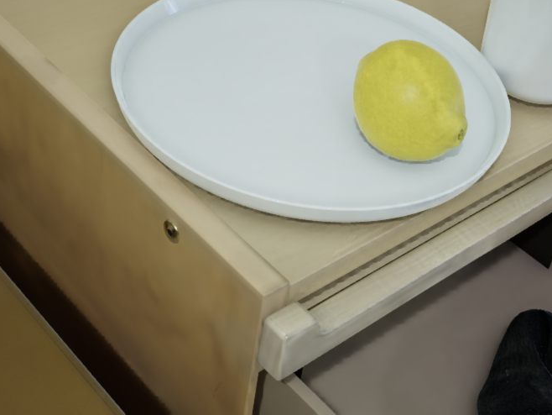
1. How far should the jaws open to grab the yellow lemon? Answer in inches. Answer in JSON.
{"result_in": 2.7}
